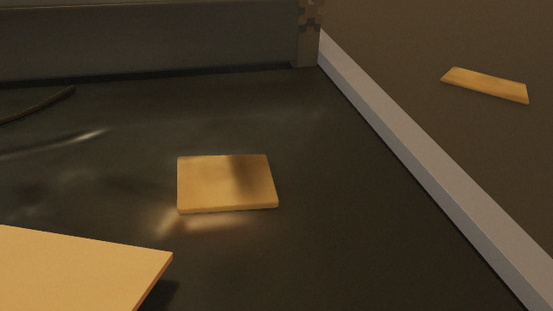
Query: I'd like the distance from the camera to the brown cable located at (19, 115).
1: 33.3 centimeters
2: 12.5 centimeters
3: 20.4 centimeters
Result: 1
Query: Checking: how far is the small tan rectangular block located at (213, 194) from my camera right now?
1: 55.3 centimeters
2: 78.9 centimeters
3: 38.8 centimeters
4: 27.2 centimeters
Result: 4
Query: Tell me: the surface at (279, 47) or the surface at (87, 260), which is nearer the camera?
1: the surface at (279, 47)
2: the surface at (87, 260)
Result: 2
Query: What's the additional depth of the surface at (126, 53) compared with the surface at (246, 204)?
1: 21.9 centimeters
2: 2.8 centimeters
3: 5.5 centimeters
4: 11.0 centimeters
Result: 4
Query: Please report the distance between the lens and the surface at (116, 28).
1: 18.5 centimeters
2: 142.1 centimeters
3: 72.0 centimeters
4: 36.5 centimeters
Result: 4
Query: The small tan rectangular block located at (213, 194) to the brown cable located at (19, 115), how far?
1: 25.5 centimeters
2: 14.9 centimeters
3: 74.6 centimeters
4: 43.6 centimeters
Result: 2
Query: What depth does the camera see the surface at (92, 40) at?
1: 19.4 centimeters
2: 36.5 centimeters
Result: 2
